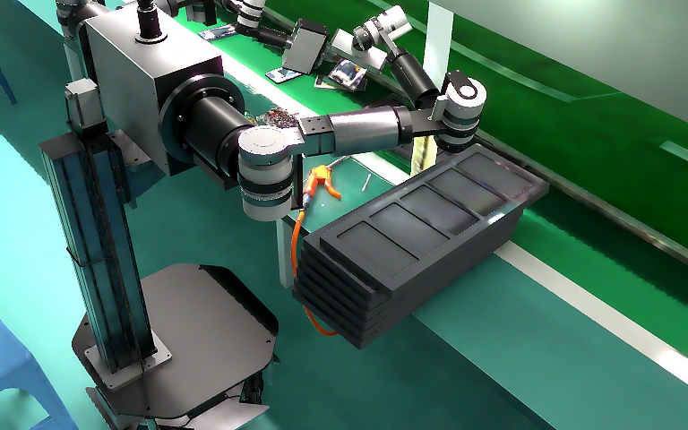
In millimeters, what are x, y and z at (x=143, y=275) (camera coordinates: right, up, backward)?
(-737, -222, -2994)

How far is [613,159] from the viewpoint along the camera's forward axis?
2.30m

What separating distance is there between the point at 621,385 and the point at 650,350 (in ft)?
0.42

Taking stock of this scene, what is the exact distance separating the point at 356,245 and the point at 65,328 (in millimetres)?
1464

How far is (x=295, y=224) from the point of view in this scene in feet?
6.83

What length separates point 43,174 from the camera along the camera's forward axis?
3.46 metres

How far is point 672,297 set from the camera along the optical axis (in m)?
1.91

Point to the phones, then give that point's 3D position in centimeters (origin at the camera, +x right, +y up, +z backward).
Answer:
(353, 74), at (2.6, 38.1, -221.4)

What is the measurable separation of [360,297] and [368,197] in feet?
1.65

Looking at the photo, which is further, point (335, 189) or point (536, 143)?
point (536, 143)

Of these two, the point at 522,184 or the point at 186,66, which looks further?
the point at 522,184

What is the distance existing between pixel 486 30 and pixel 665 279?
1.28m

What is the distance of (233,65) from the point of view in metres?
2.68

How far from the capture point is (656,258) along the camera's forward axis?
2009 mm

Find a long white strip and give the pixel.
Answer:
[577, 294]

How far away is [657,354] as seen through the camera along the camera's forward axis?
173.9 centimetres

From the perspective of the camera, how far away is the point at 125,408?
2.14 meters

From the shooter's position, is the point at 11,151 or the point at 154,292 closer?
the point at 154,292

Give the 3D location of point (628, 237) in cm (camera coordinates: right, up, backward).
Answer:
(72.3, -5.8, -206.8)
